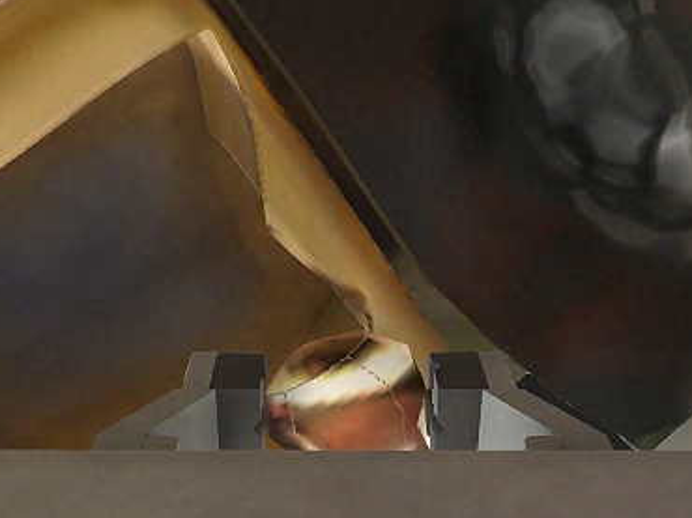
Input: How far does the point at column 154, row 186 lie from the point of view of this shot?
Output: 12.7 in
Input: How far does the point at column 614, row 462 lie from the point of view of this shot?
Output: 4.6 in
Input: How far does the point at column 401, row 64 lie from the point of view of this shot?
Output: 10.2 in
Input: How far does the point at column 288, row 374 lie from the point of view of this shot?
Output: 6.4 in
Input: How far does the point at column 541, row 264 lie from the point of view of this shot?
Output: 12.9 in
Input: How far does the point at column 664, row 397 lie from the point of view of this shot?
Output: 13.5 in
